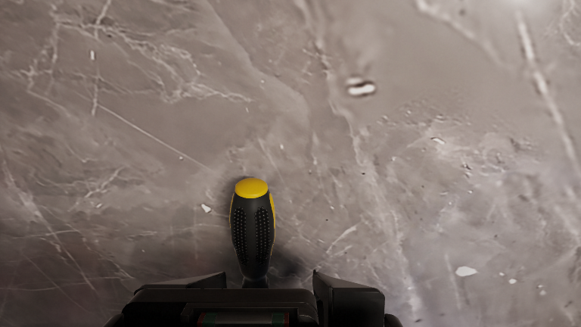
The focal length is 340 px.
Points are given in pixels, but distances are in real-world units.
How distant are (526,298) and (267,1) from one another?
26.3cm

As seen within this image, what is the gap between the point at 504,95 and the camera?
0.183 metres

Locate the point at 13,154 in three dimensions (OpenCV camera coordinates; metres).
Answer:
(-0.153, -0.005, 0.191)

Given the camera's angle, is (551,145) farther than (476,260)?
No

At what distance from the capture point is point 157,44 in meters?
0.168

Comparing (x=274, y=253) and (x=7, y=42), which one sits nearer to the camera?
(x=7, y=42)

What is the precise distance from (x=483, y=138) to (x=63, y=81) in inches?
8.92

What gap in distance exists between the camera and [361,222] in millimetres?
215

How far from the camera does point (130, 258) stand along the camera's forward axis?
223 millimetres

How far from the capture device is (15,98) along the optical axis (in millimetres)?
178

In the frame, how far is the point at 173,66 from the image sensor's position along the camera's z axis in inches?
6.81

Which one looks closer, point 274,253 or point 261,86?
point 261,86

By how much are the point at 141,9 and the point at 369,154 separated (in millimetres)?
138

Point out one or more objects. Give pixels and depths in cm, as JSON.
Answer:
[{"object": "black screwdriver", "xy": [251, 252], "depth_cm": 19.1}]

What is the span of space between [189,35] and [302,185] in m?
0.101

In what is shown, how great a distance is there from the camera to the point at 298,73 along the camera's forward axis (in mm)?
176

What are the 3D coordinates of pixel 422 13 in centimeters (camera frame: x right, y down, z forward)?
(6.4, -7.2, 16.5)

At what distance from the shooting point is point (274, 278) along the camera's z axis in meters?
0.233
